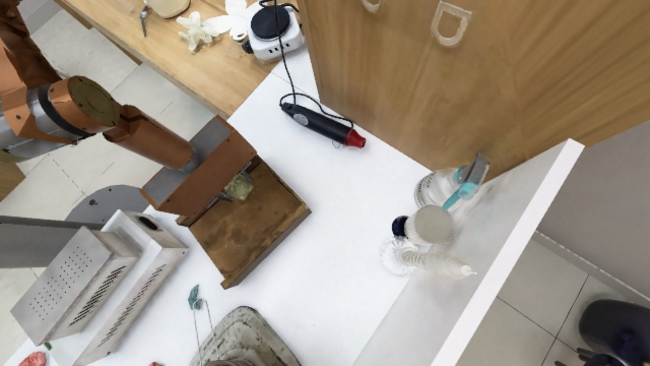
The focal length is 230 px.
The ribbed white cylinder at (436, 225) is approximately 3 inches in width.
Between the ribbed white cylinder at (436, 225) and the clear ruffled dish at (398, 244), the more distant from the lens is the clear ruffled dish.
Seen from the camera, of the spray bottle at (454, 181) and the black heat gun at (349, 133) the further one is the black heat gun.
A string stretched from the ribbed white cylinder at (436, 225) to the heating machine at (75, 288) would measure 25 inches.
